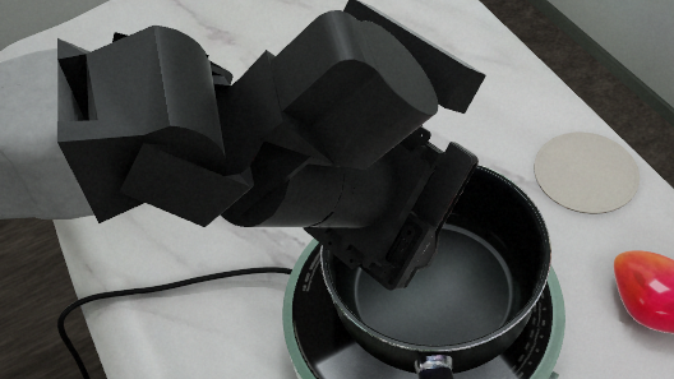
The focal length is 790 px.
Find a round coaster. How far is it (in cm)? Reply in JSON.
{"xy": [578, 158], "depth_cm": 93.7}
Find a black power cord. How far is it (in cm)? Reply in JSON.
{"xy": [134, 291], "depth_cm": 81.6}
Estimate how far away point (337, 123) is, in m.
0.37
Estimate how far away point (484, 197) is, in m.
0.76
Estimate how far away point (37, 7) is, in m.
1.82
